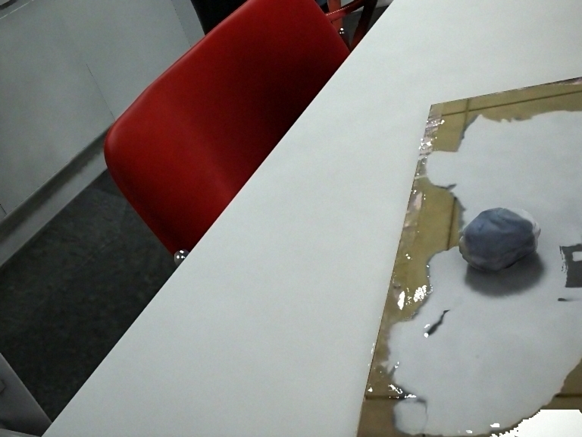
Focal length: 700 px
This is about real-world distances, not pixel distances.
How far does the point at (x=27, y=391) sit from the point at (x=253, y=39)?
48.2 cm
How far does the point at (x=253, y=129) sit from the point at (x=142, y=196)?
26.6 cm
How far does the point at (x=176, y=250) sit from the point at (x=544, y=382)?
37.6 cm
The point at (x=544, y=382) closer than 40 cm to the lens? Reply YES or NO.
YES
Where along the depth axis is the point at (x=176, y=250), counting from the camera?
58.1 cm
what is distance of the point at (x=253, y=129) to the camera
80.9 cm
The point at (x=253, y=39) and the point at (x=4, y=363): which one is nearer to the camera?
the point at (x=4, y=363)
